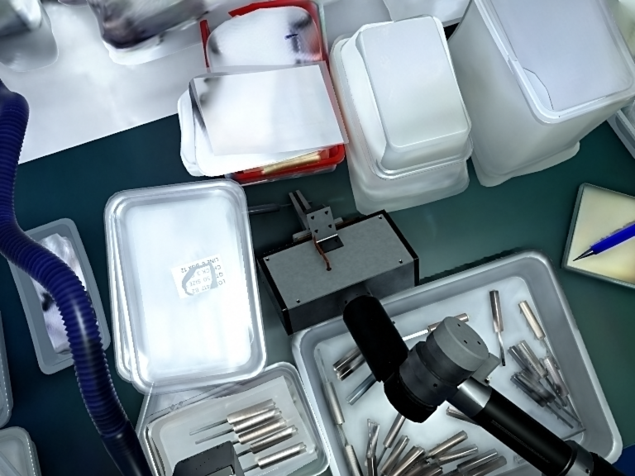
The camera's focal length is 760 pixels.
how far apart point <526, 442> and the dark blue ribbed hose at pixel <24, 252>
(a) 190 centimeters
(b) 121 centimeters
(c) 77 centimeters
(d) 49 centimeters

(d)

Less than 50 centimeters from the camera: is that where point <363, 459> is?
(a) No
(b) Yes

(a)

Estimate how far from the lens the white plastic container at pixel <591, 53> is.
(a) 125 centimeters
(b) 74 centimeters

(b)

